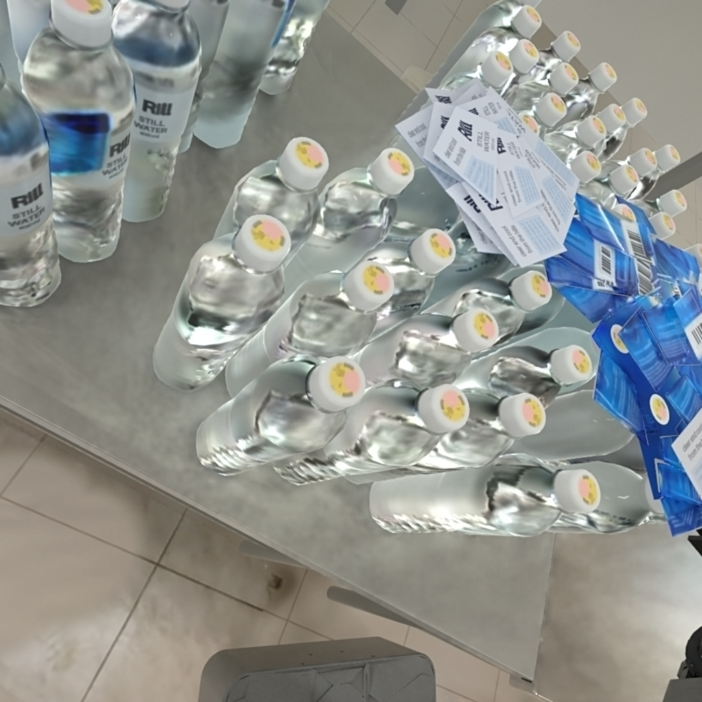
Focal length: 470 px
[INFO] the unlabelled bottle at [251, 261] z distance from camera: 25 cm
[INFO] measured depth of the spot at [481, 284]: 39 cm
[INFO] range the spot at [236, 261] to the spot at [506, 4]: 52 cm
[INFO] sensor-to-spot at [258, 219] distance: 25 cm
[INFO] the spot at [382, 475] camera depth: 44 cm
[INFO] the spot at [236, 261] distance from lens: 27 cm
